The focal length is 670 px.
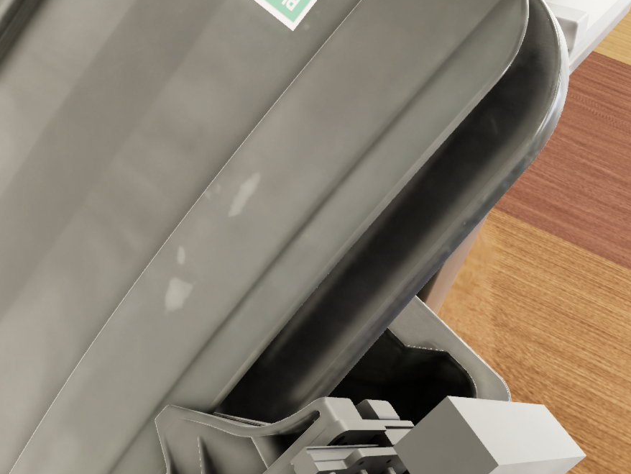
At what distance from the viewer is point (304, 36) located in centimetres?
36.0

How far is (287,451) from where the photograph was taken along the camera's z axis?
0.26 meters

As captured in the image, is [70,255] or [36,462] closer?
[36,462]

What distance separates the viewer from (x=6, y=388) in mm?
432

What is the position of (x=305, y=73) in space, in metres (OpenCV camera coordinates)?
(-0.005, -0.082, 0.336)

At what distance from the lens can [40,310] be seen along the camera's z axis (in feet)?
1.40

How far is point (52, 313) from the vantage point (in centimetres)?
41.8

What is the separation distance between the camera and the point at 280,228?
1.051 ft

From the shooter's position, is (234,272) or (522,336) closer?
(234,272)

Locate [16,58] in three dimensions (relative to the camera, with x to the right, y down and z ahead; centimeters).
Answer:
(-21.3, -12.7, 48.4)

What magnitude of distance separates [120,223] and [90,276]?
0.124 ft

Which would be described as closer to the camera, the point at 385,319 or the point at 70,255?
the point at 385,319

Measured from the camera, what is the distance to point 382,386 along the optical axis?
2.611ft

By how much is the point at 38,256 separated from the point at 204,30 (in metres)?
0.18

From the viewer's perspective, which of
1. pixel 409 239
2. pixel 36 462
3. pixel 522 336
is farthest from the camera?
pixel 522 336

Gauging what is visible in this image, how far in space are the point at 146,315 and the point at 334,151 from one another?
0.435ft

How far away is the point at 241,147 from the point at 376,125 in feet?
0.25

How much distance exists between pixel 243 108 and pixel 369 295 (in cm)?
12.5

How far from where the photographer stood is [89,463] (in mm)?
359

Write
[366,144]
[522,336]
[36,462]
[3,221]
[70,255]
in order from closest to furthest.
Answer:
[366,144] → [36,462] → [70,255] → [3,221] → [522,336]

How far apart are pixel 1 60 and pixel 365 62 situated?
30.8 cm

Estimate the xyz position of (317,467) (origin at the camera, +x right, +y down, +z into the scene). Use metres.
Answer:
(0.001, 0.079, 0.227)

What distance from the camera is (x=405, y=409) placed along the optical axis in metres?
0.83
